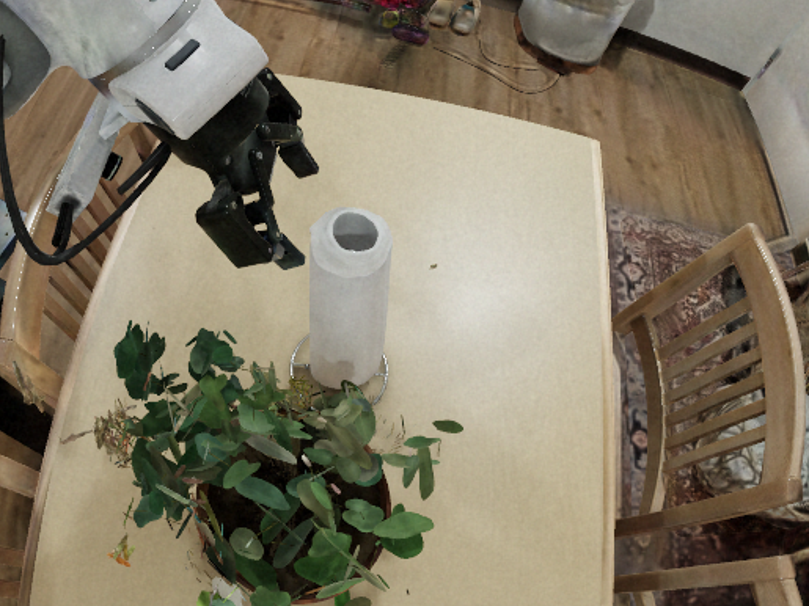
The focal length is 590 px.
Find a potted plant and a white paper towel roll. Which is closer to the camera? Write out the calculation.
Potted plant: at (303, 468), depth ~ 60.7 cm
White paper towel roll: at (349, 300), depth ~ 52.2 cm
Comparison: 52.2 < 60.7
Closer: white paper towel roll
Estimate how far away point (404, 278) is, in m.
0.819
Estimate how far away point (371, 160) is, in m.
0.886
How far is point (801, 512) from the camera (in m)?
1.483
